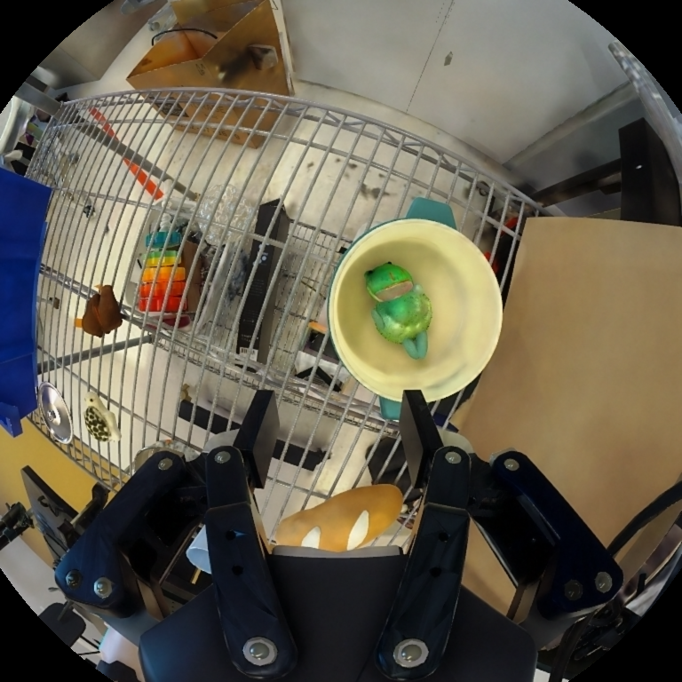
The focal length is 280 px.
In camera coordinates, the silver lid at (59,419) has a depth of 24.7 centimeters.
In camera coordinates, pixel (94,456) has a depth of 104.1 centimeters.
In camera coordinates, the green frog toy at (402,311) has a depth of 20.5 centimeters.
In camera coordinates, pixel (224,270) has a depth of 75.2 centimeters.
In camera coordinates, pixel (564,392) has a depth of 17.3 centimeters.
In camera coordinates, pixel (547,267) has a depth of 20.1 centimeters.
